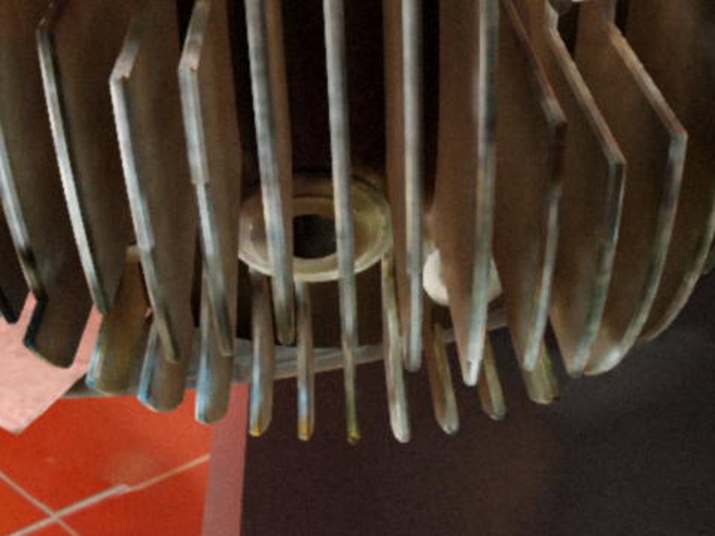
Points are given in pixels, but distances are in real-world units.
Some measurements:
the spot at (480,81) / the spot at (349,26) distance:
1.5 inches.
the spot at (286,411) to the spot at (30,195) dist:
10.8 inches.
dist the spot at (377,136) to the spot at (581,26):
1.6 inches.
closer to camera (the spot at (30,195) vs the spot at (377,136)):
The spot at (30,195).
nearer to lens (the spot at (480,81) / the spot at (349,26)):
The spot at (480,81).
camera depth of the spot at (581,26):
6.3 inches.
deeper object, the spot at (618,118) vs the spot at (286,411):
The spot at (286,411).
